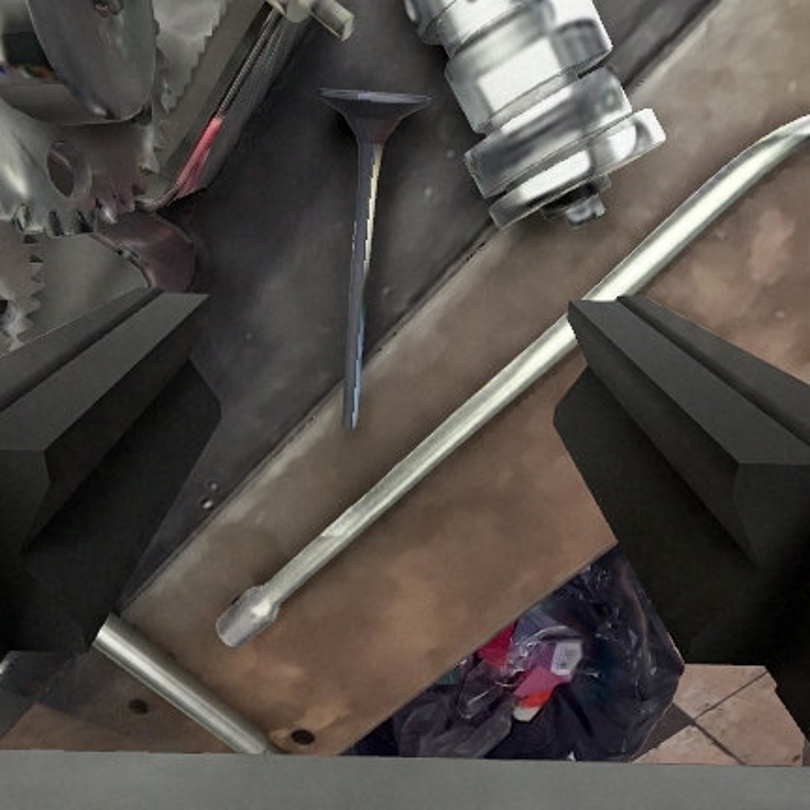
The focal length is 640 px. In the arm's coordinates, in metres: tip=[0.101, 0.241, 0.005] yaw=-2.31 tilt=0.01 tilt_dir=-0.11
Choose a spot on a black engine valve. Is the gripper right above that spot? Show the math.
Black engine valve: at (372, 107)
Where the gripper would land: (390, 268)
Gap right in the image ≈ -0.004 m
Gap up in the image ≈ 0.040 m
Image right, in the arm's axes = (cos(yaw), sin(yaw)) = (cos(-2.31), sin(-2.31)) = (-0.674, -0.739)
Image up, in the arm's axes = (-sin(yaw), cos(yaw)) = (0.739, -0.674)
Move = gap right * image right + gap up * image up = -0.004 * (-0.674, -0.739) + 0.040 * (0.739, -0.674) = (0.032, -0.024) m
Target = tip + move = (0.101, 0.241) + (0.032, -0.024) = (0.133, 0.217) m
Length of the move = sqrt(0.032^2 + (-0.024)^2) = 0.040 m
Lined up (within 0.02 m)? 0.040 >= 0.02, so no
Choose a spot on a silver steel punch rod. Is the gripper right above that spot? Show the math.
Silver steel punch rod: at (147, 666)
Where the gripper would land: (390, 268)
Gap right in the image ≈ -0.080 m
Gap up in the image ≈ -0.135 m
Image right, in the arm's axes = (cos(yaw), sin(yaw)) = (cos(-2.31), sin(-2.31)) = (-0.674, -0.739)
Image up, in the arm's axes = (-sin(yaw), cos(yaw)) = (0.739, -0.674)
Move = gap right * image right + gap up * image up = -0.080 * (-0.674, -0.739) + (-0.135) * (0.739, -0.674) = (-0.046, 0.150) m
Target = tip + move = (0.101, 0.241) + (-0.046, 0.150) = (0.055, 0.391) m
Length of the move = sqrt((-0.046)^2 + 0.150^2) = 0.157 m
Lined up (within 0.02 m)? 0.157 >= 0.02, so no
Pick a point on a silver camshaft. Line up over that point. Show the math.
Silver camshaft: at (559, 147)
Where the gripper would land: (390, 268)
Gap right in the image ≈ 0.035 m
Gap up in the image ≈ 0.032 m
Image right, in the arm's axes = (cos(yaw), sin(yaw)) = (cos(-2.31), sin(-2.31)) = (-0.674, -0.739)
Image up, in the arm's axes = (-sin(yaw), cos(yaw)) = (0.739, -0.674)
Move = gap right * image right + gap up * image up = 0.035 * (-0.674, -0.739) + 0.032 * (0.739, -0.674) = (0.000, -0.047) m
Target = tip + move = (0.101, 0.241) + (0.000, -0.047) = (0.101, 0.194) m
Length of the move = sqrt(0.000^2 + (-0.047)^2) = 0.047 m
Already lined up (within 0.02 m)? 0.047 >= 0.02, so no
